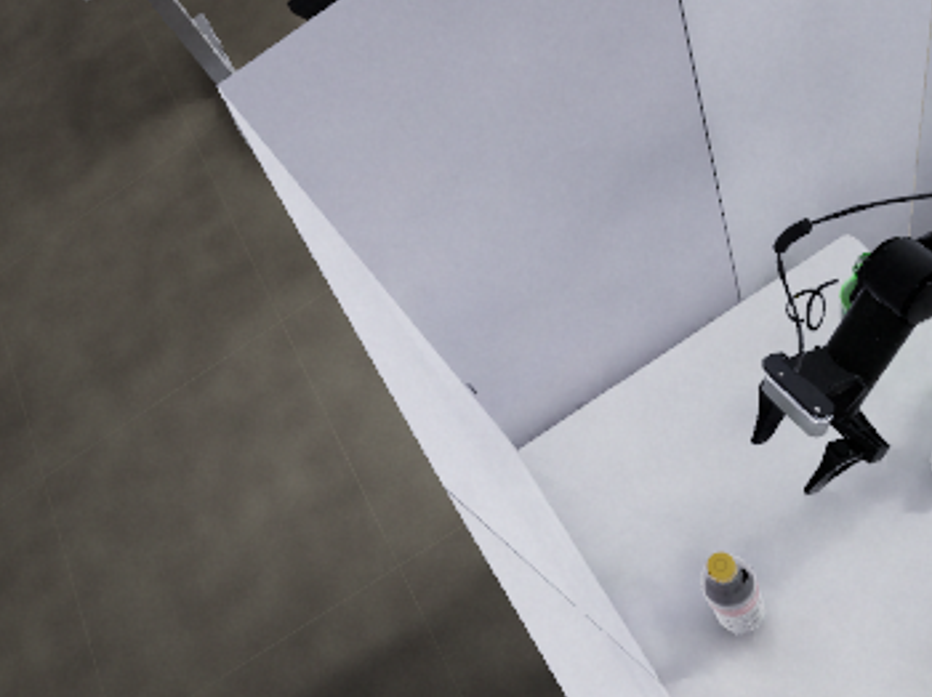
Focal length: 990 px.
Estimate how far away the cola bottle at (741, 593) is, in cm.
110.9
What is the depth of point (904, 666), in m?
1.180
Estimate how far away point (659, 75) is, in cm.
100.8
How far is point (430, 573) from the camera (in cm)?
225.1
